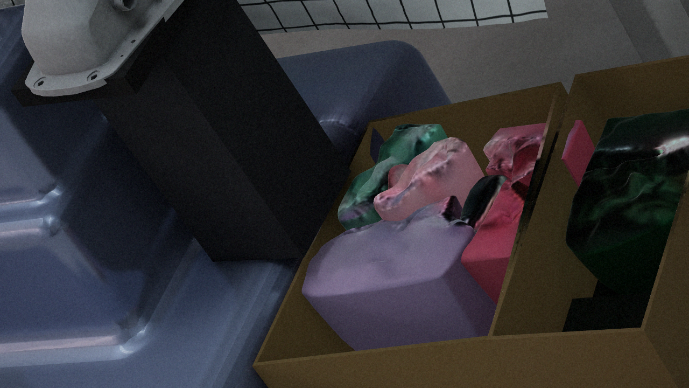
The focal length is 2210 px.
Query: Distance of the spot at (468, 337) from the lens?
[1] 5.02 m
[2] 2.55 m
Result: 2
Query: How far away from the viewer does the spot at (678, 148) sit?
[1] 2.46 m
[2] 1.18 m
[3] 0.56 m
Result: 1
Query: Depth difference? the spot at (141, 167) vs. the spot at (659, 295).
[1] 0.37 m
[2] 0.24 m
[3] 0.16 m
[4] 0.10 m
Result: 1
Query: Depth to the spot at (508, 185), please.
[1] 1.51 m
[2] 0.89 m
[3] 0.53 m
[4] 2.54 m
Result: 4
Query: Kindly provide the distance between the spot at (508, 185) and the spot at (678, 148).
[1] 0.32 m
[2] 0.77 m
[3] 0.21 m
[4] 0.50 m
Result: 3
